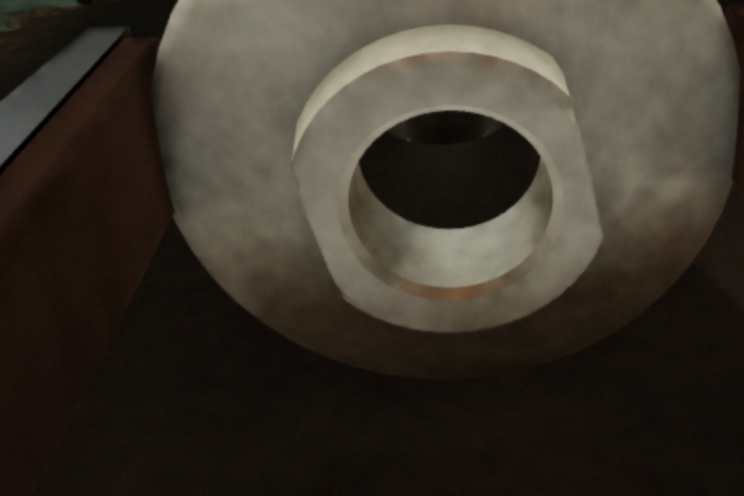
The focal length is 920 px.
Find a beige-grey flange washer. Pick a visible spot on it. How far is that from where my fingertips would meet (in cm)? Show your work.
Where the fingertips would meet: pixel (447, 94), depth ~ 8.6 cm
Beige-grey flange washer: pixel (265, 163), depth ~ 7.8 cm
Forward = object depth - fingertip depth = 7.8 - 8.6 = -0.8 cm
Right of the fingertips ~ -1.5 cm
Down from the fingertips ~ 0.6 cm
Straight-line distance = sqrt(forward**2 + right**2 + down**2) = sqrt((-0.8)**2 + (-1.5)**2 + 0.6**2) = 1.8 cm
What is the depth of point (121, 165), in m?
0.071
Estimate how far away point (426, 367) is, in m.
0.091
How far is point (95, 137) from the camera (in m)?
0.066
